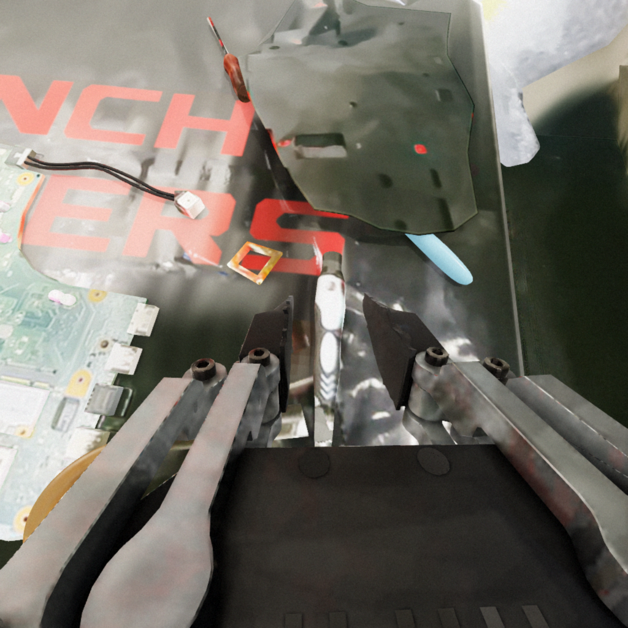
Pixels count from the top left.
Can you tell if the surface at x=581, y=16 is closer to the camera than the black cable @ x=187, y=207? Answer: nope
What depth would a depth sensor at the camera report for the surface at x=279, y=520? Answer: Relative to the camera, the surface at x=279, y=520 sits at a depth of 1.4 in.
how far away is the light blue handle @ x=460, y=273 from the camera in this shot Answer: The range from the camera to the light blue handle @ x=460, y=273 is 6.0 in.
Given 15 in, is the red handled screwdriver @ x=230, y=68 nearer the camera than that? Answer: yep
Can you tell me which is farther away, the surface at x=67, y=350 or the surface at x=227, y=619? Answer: Measured from the camera, the farther of the surface at x=67, y=350 and the surface at x=227, y=619 is the surface at x=67, y=350.
